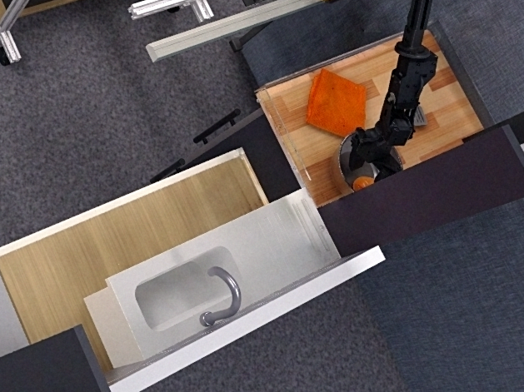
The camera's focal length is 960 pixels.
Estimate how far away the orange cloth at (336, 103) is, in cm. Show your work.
Physical span ≈ 10.3 cm
Edge pixels: (309, 94), (365, 114)
Span in pixels = √((365 − 309)² + (114 − 94)²) = 59 px
Depth = focal length × physical span ÷ span in pixels = 960 × 10.3 ÷ 59 = 167.6 cm
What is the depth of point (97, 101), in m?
2.109
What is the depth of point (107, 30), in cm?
218.4
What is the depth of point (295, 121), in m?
1.546
